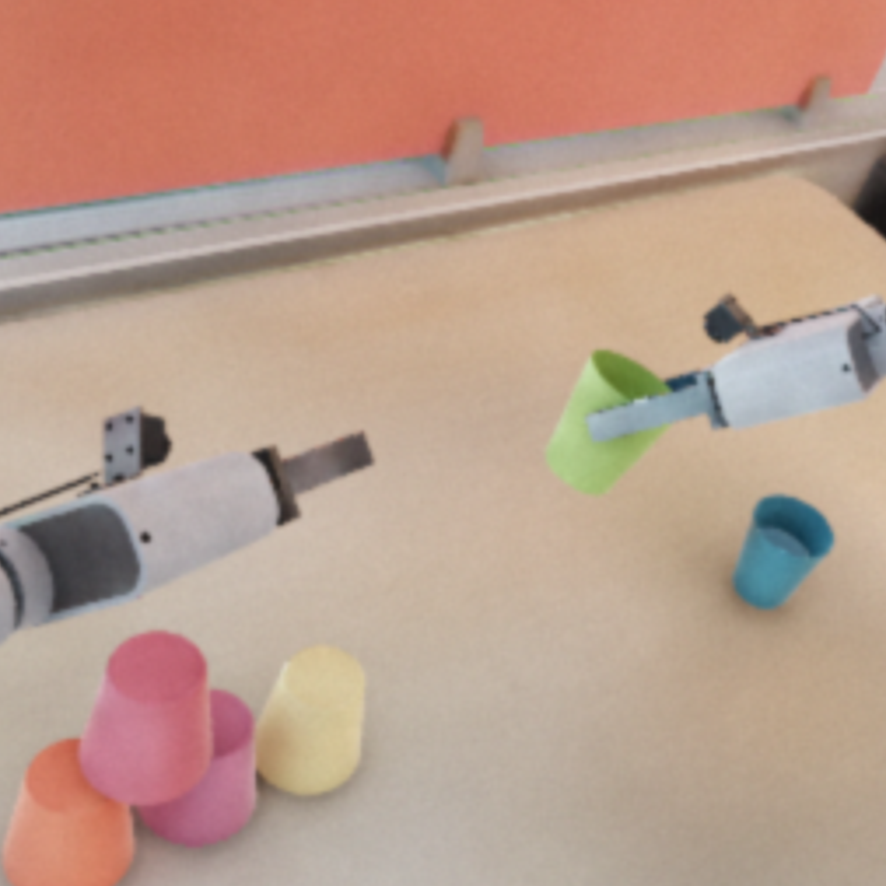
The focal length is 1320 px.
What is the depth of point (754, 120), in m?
1.80
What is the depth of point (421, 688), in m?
1.00
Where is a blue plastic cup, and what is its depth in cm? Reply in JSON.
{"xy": [775, 562], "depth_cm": 112.8}
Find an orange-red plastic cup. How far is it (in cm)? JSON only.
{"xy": [71, 863], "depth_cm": 77.8}
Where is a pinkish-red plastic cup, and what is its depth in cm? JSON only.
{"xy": [141, 695], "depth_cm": 73.1}
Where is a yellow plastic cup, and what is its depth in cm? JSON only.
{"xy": [313, 712], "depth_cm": 86.0}
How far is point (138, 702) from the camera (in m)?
0.73
